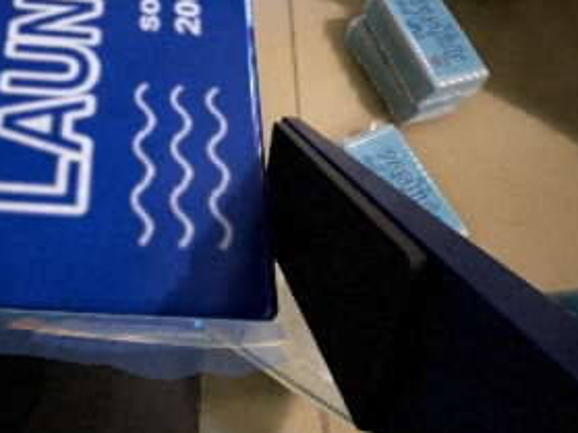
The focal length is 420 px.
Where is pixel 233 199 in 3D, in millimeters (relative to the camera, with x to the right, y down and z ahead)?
(-12, -4, 81)

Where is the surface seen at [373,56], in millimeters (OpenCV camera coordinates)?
(66, -141, 385)

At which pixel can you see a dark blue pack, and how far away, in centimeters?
(63,241), 6.8 centimeters

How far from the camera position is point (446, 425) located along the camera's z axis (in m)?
0.050

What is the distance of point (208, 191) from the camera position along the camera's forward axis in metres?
0.080

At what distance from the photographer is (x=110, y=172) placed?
7.3 centimetres

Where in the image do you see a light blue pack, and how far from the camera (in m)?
(431, 65), 0.351 m

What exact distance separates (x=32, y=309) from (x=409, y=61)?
0.348 m

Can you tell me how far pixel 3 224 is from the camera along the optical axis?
0.065 m

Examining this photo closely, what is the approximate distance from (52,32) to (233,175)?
0.049m

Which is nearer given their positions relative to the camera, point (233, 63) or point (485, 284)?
point (485, 284)

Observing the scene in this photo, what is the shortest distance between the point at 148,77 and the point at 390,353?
2.49 inches

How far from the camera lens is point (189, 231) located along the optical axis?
7.7cm

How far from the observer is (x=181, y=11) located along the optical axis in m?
0.086

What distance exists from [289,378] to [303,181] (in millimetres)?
168

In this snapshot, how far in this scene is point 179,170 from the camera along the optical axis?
78 millimetres

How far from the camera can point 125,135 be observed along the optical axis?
76 mm

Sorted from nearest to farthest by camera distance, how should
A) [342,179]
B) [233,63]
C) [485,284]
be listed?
[485,284] < [342,179] < [233,63]

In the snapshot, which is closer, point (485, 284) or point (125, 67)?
point (485, 284)
